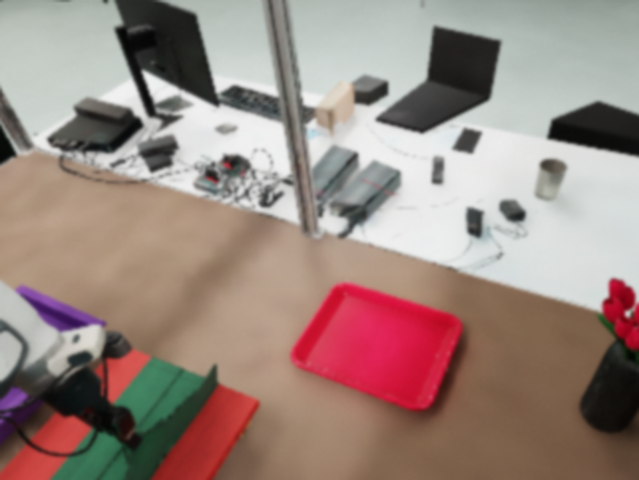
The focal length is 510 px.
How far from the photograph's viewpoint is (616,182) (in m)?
1.513

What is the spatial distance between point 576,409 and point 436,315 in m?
0.357

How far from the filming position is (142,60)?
217.0 cm

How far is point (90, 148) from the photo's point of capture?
1.894 m

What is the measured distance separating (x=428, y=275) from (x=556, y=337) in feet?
1.131

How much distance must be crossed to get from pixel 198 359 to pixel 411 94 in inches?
52.58

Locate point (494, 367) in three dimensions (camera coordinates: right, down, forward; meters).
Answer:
(0.390, 0.282, 1.072)

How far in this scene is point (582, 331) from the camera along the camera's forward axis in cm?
111.5

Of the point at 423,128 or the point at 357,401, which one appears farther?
the point at 423,128

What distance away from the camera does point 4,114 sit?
1840 mm

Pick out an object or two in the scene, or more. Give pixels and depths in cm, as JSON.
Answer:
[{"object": "screen", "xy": [146, 16], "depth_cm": 194.2}, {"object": "red tray", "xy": [369, 337], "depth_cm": 116.7}, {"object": "vase", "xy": [636, 365], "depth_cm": 80.7}]

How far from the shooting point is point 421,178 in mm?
1624

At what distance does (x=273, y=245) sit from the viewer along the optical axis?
1445mm

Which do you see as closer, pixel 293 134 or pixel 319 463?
pixel 319 463

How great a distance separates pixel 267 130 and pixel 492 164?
826mm

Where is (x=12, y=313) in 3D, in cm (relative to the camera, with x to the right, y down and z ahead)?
(-40.2, 10.0, 70.3)

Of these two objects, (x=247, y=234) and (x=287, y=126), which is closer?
(x=287, y=126)

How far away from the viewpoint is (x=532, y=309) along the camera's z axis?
1.178 meters
